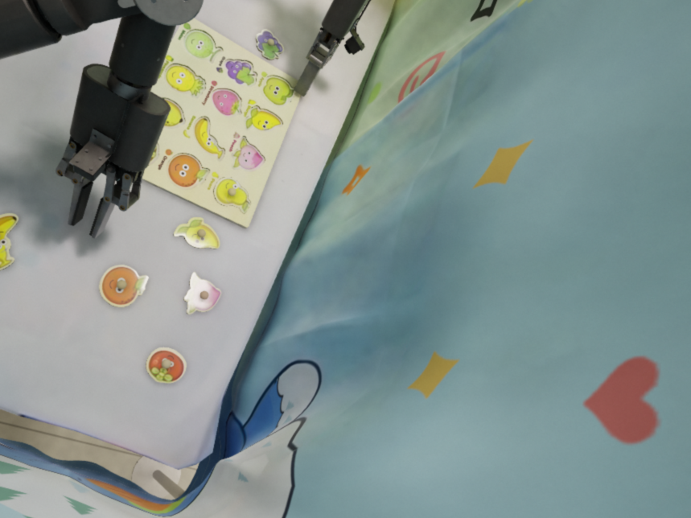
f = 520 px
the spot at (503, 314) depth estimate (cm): 36.1
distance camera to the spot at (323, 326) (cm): 58.8
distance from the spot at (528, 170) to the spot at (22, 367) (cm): 62.6
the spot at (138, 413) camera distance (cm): 68.8
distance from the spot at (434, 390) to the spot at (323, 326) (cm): 22.7
